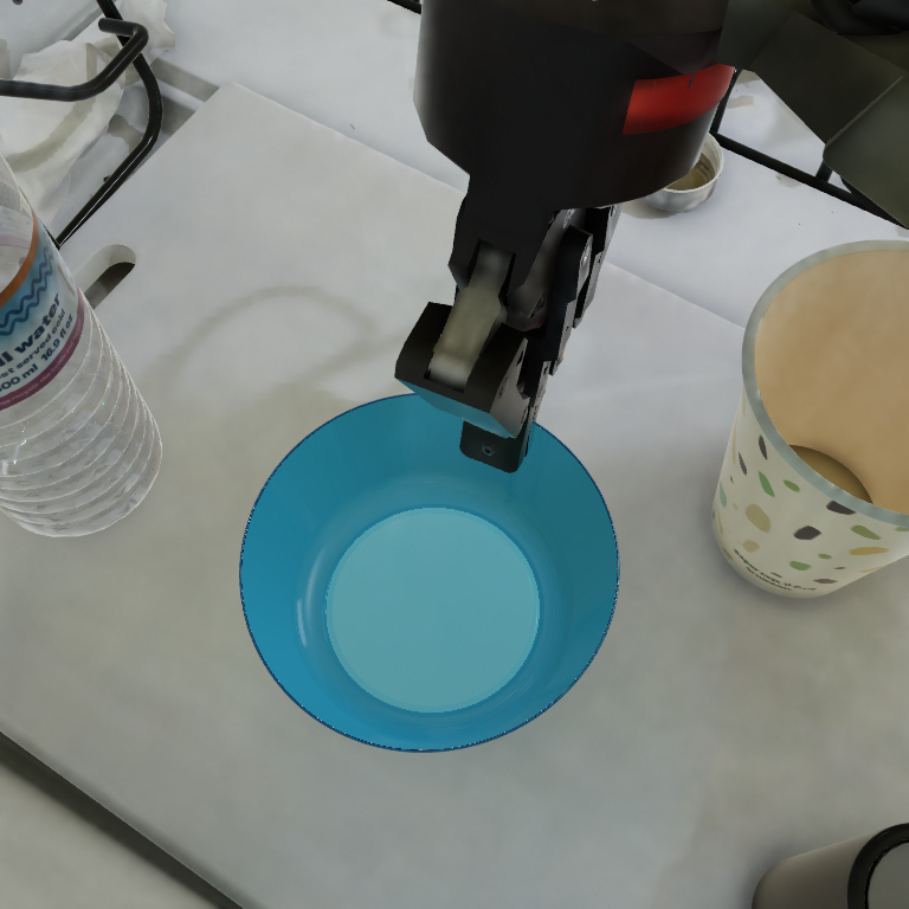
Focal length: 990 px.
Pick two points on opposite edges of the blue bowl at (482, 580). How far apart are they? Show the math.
Actual size ≈ 12.1 cm
Opposite edges: (244, 535), (611, 620)
Apparent size = √((611 - 244)² + (620 - 535)²) = 377 px
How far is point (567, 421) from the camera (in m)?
0.393
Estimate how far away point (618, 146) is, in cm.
21.6
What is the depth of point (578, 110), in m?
0.209
